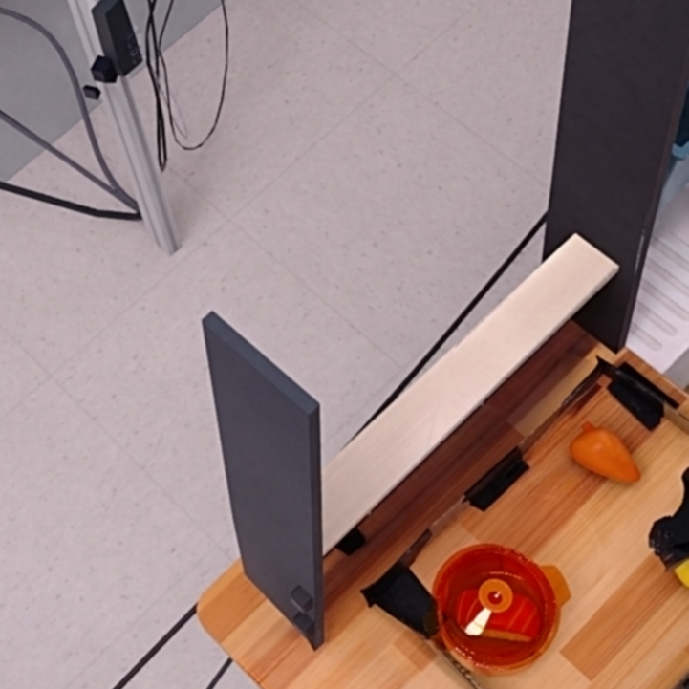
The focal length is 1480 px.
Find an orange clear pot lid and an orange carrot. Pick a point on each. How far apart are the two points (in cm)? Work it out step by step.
Orange clear pot lid: pixel (476, 606), depth ~ 103.5 cm
Orange carrot: pixel (594, 442), depth ~ 110.2 cm
Gap across the image ~ 14.6 cm
Depth gap = 110.2 - 103.5 = 6.7 cm
Straight-line distance = sqrt(gap across the image**2 + depth gap**2) = sqrt(14.6**2 + 6.7**2) = 16.1 cm
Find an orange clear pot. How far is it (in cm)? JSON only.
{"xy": [561, 594], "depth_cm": 104.6}
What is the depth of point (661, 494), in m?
1.110
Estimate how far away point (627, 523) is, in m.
1.104
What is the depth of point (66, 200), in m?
1.942
